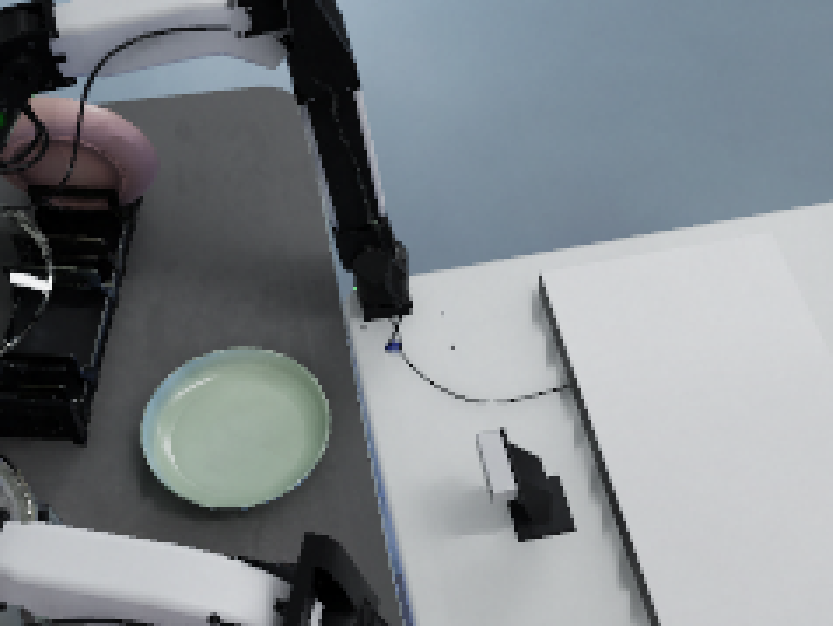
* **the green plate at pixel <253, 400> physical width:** 0.2 meters.
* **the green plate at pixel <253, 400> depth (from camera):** 1.4 meters.
